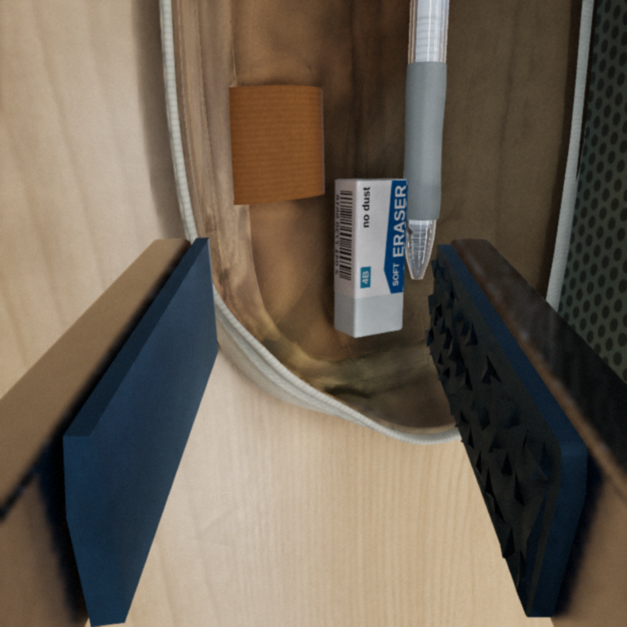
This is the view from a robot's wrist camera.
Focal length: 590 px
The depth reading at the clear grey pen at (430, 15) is 15.3 cm.
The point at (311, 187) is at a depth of 14.9 cm.
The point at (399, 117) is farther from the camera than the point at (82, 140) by 3.4 cm.
